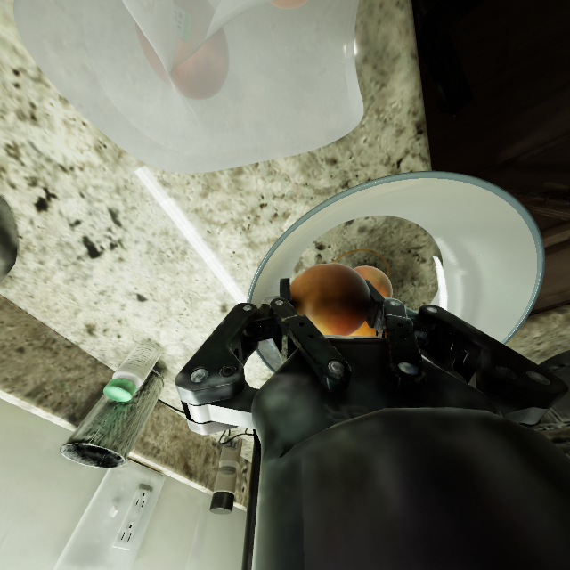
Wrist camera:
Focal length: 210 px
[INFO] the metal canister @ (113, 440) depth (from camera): 29.8 cm
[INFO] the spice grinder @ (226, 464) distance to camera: 52.5 cm
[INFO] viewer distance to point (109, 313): 35.0 cm
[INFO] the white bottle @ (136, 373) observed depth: 33.6 cm
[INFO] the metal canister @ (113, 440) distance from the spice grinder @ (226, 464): 33.9 cm
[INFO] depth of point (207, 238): 27.8 cm
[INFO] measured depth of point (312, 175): 23.8 cm
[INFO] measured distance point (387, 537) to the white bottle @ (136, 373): 41.5 cm
